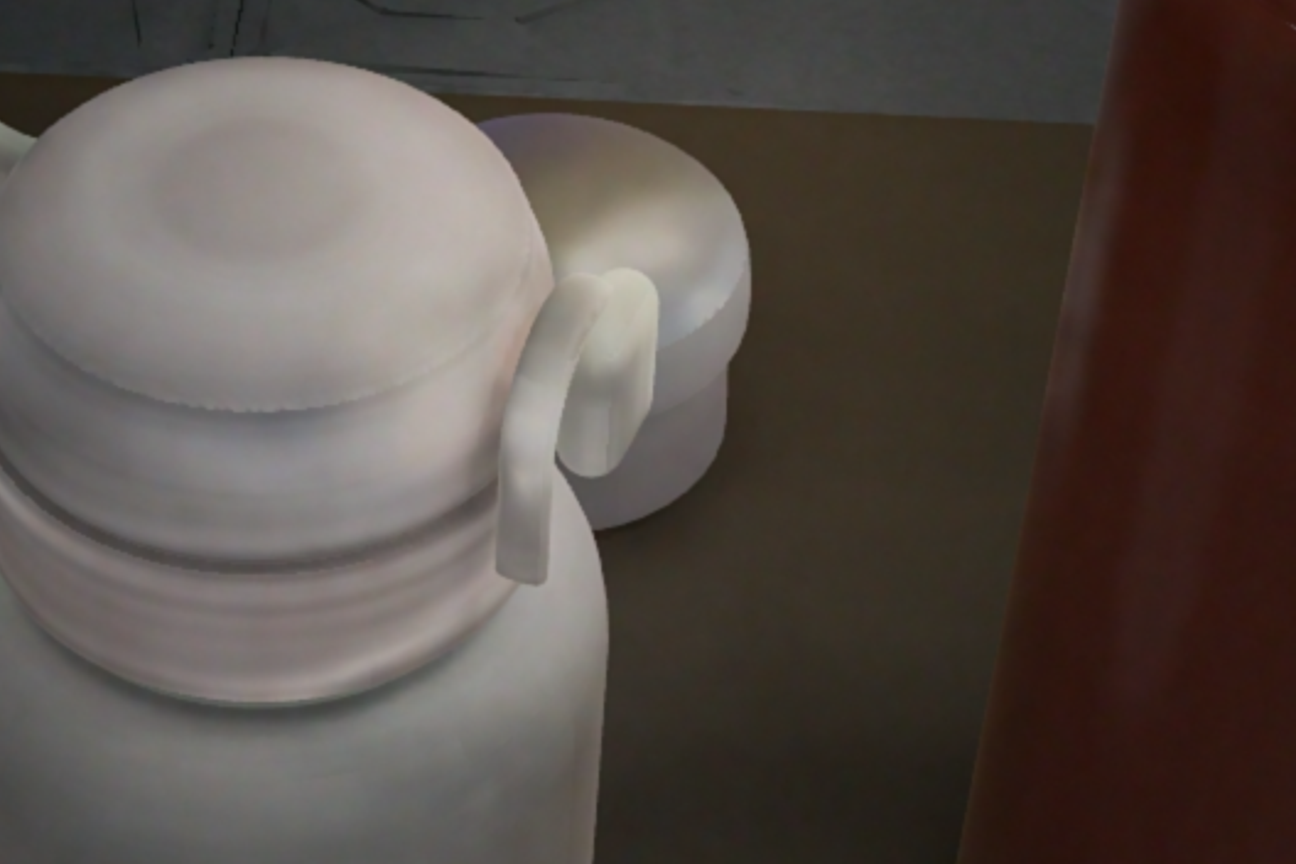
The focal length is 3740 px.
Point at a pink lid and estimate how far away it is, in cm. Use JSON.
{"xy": [158, 364], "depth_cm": 39.1}
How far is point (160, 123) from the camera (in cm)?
41.5
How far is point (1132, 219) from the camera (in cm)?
48.3
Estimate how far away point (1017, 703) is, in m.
0.552
